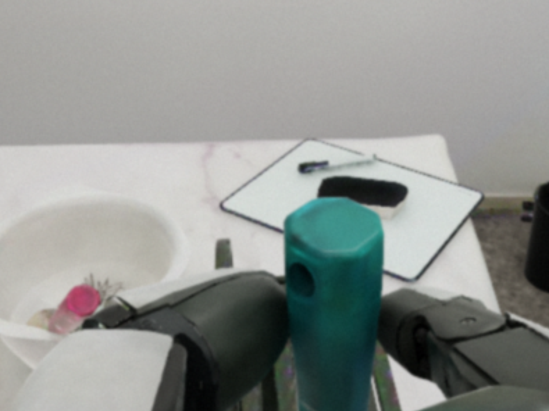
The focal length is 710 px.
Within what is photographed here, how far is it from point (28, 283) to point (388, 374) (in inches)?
19.53

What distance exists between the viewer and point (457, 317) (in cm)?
15.2

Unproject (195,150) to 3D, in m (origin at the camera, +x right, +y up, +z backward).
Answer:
(-0.119, 0.083, -1.090)

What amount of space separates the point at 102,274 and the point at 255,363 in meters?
0.66

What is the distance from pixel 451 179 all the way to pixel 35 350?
1.996 ft

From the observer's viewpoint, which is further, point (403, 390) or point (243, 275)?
point (403, 390)

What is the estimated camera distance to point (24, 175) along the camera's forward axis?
104.8 cm

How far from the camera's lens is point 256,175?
1.02m

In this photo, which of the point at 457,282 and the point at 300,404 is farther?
the point at 457,282

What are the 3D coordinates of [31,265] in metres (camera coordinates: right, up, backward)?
(-0.253, -0.063, -0.763)

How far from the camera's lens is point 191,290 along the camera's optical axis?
0.16 metres

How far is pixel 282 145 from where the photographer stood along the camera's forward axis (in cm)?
109.6

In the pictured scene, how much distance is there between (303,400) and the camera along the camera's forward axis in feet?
0.62

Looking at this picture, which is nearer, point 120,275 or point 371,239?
point 371,239

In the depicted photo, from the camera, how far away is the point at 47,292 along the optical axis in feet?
2.56

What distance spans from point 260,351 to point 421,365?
0.04m

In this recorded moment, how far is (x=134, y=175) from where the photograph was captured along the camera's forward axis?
1.04 metres

